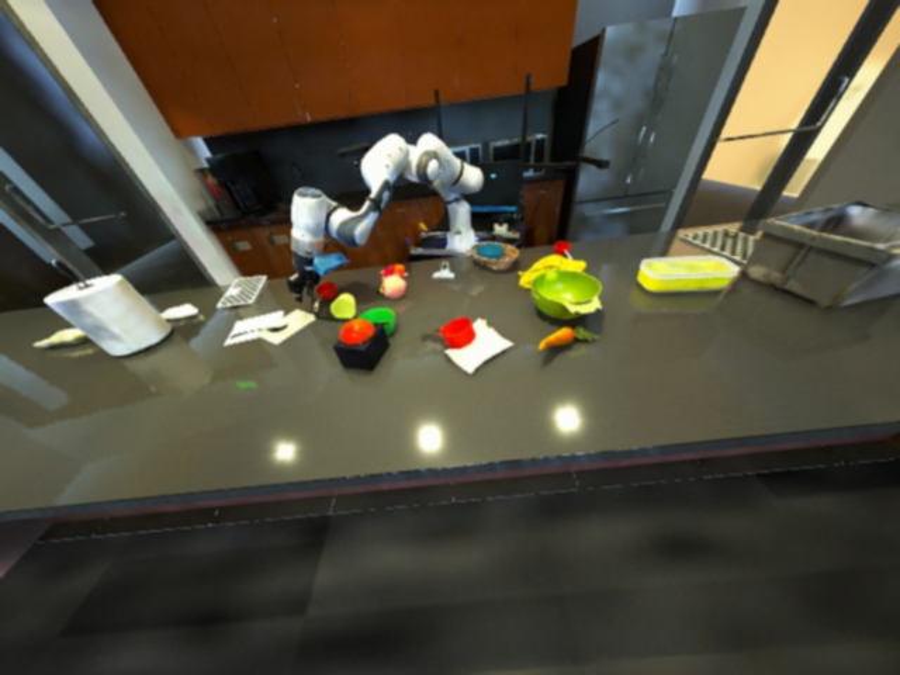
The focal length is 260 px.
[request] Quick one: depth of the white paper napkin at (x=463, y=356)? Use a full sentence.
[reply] From where the picture was taken, the white paper napkin at (x=463, y=356) is about 68.3 cm away.
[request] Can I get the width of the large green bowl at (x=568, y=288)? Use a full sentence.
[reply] Side to side, the width of the large green bowl at (x=568, y=288) is about 19.6 cm.
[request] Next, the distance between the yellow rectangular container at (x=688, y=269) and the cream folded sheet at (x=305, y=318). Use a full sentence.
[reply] As the crow flies, the yellow rectangular container at (x=688, y=269) to the cream folded sheet at (x=305, y=318) is 131.2 cm.
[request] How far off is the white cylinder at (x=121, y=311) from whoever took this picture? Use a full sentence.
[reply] Relative to the camera, the white cylinder at (x=121, y=311) sits at a depth of 81.3 cm.
